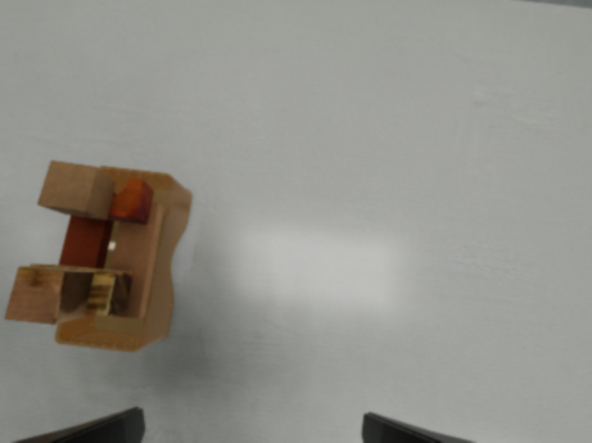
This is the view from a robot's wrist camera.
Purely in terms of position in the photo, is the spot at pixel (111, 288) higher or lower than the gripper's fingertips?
Higher.
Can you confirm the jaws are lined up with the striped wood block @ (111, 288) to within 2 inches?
No.
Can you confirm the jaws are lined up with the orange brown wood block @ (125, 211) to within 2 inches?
No.
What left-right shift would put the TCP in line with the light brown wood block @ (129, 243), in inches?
Left by 3.9 inches.
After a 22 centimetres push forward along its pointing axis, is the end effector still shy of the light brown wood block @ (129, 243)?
No.
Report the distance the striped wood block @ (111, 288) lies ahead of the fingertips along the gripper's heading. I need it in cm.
8.0 centimetres.
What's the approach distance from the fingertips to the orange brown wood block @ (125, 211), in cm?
10.4 centimetres.
